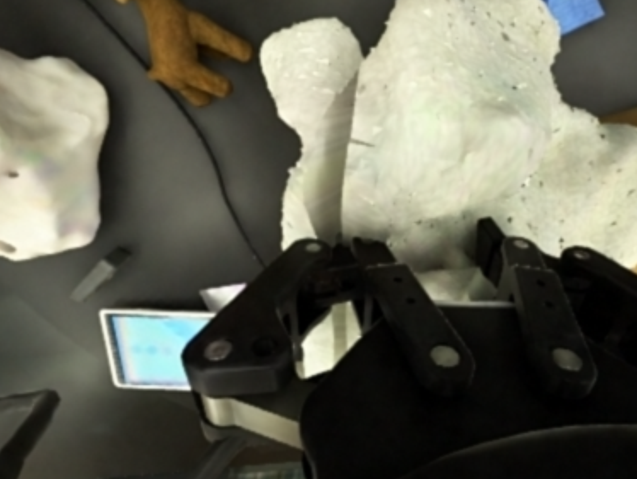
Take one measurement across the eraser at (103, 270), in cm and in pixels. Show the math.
Physical size ≈ 13.3 cm
Opposite edges: (76, 300), (124, 249)
Apparent size = √((124 - 76)² + (300 - 249)²) = 70 px
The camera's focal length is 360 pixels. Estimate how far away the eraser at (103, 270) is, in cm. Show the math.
Depth = focal length × physical size / apparent size = 360 × 13.3 / 70 = 68.4 cm
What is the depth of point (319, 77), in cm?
13.7
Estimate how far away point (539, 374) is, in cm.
7.3
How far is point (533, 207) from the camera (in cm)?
15.8
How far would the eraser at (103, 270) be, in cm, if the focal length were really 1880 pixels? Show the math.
Depth = focal length × physical size / apparent size = 1880 × 13.3 / 70 = 357.2 cm
